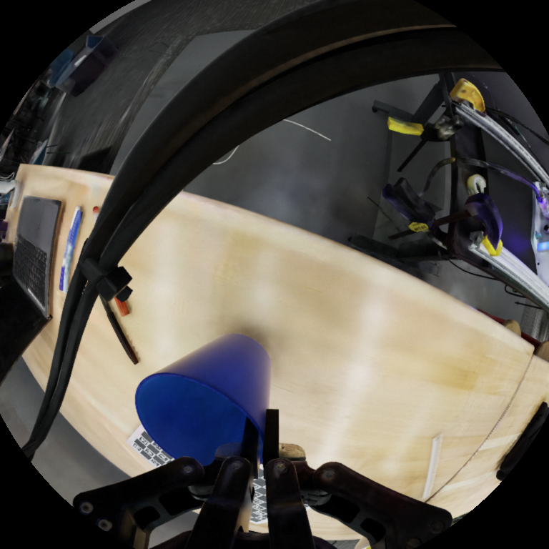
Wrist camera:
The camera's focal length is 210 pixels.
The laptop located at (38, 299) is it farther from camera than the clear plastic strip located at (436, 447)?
yes

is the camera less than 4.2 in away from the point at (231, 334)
no

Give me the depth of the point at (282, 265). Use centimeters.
18.8 cm.

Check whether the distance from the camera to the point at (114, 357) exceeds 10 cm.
yes

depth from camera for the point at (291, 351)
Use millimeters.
Depth: 190 mm.

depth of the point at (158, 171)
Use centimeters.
The camera is 2.5 cm from the point at (158, 171).

